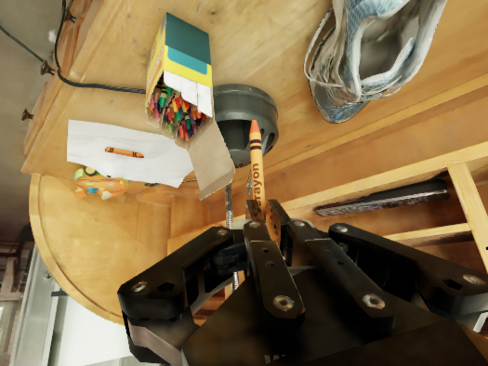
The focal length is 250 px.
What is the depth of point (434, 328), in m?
0.041
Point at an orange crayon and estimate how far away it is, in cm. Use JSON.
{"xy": [256, 181], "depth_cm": 17.4}
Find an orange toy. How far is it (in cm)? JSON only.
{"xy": [93, 186], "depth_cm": 60.9}
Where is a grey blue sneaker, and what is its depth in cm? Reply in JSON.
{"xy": [383, 33], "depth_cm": 29.9}
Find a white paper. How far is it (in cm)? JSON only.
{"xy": [80, 142], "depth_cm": 51.2}
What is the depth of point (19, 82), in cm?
127.1
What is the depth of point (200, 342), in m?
0.069
